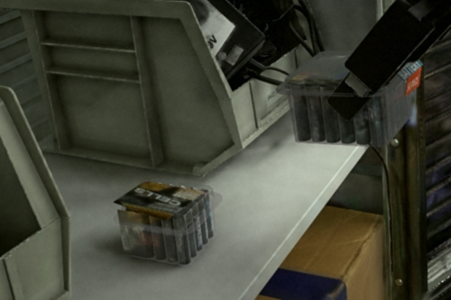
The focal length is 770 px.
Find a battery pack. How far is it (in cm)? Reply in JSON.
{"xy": [180, 210], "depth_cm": 60.4}
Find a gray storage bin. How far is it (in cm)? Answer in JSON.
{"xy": [89, 82], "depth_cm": 80.6}
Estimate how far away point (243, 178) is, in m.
0.747
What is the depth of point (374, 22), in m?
0.847
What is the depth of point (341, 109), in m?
0.525
